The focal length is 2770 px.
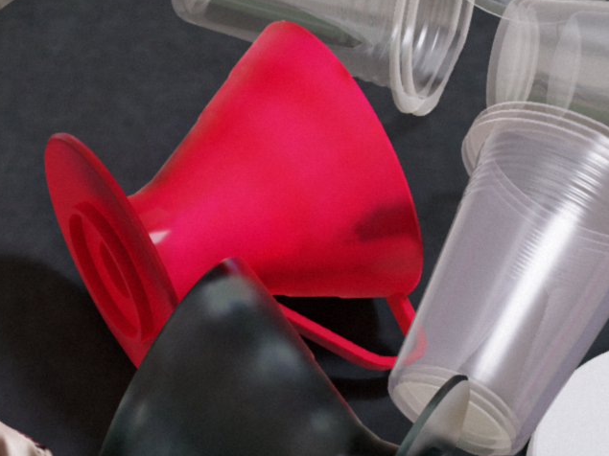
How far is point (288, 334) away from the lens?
74.2 centimetres

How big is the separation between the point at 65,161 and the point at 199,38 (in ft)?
0.395

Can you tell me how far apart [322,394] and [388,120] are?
155mm

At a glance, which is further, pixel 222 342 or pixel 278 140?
pixel 278 140

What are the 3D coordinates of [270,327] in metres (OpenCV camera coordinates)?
(-0.009, 0.026, 0.737)

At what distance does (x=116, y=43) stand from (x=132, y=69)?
1.2 cm

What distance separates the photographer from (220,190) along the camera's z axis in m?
0.772

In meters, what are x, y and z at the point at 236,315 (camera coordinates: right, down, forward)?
(-0.018, 0.023, 0.730)

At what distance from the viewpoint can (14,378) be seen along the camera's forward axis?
809 millimetres

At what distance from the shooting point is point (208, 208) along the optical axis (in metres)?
0.772

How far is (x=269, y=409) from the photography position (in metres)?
0.724

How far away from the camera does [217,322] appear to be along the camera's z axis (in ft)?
2.377

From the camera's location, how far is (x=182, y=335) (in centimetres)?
71.8

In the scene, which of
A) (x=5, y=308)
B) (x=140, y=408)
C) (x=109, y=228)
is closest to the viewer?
(x=140, y=408)

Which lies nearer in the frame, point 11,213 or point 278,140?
point 278,140

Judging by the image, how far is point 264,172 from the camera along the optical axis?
770 millimetres

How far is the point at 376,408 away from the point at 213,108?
0.100 metres
